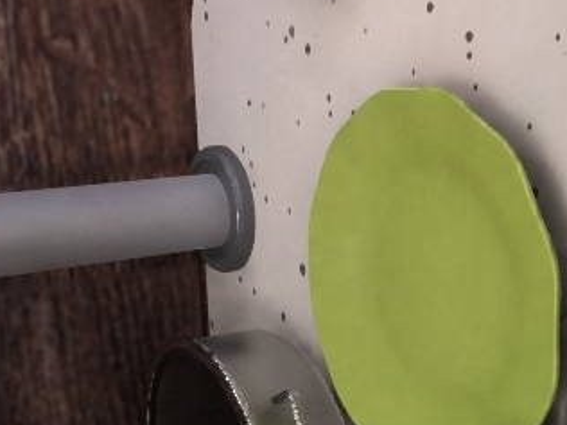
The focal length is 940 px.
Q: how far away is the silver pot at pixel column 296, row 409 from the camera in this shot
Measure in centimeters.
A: I'd estimate 26 centimeters.
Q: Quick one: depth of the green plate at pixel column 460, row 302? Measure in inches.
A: 9 inches or so.
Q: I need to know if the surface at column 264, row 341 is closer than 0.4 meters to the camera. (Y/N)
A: Y.
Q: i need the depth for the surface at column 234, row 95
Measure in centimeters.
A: 32 centimeters, roughly.
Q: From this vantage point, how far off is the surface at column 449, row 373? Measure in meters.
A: I'd say 0.22 meters.
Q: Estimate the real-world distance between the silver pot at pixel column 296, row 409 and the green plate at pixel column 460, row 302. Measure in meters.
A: That's roughly 0.06 meters.
